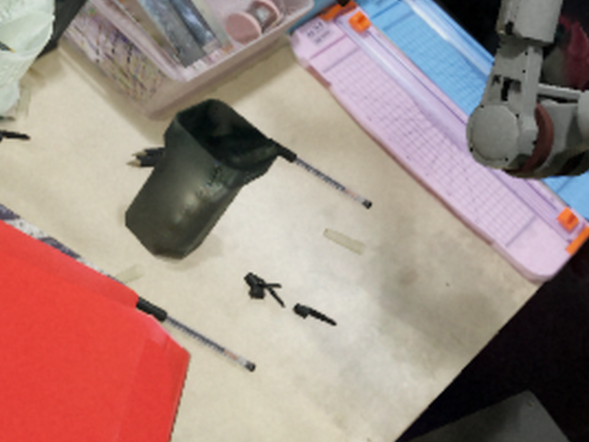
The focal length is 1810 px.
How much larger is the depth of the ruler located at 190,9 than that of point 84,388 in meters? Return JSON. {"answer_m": 0.52}
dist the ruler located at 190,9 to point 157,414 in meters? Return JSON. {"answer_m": 0.62}
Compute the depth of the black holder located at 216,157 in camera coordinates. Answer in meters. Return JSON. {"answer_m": 1.74}
